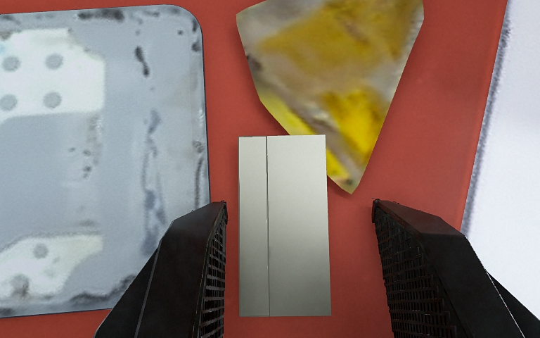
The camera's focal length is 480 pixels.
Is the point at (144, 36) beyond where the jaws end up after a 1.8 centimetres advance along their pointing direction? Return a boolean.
true
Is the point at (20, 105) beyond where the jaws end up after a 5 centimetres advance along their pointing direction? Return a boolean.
false
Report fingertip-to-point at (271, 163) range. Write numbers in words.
one centimetre
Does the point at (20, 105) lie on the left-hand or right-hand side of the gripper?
left
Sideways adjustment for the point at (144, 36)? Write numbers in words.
four centimetres left
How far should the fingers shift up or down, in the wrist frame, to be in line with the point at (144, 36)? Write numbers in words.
three centimetres up
